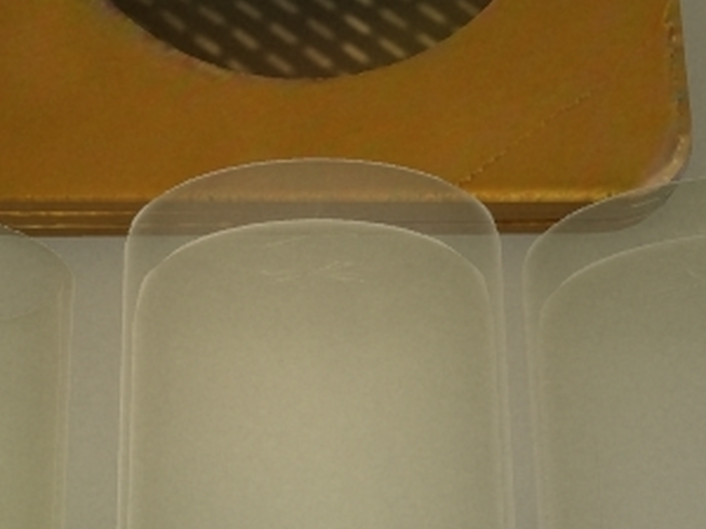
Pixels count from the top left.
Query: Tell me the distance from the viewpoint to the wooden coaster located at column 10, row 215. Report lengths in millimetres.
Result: 274 mm
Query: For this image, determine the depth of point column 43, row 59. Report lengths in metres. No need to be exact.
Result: 0.28 m
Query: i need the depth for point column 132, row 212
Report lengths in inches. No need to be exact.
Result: 11 in
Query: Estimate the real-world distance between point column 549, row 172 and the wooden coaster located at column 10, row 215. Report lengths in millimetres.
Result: 102 mm
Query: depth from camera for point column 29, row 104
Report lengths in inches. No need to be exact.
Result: 11 in
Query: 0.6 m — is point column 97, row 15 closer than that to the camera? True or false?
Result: true
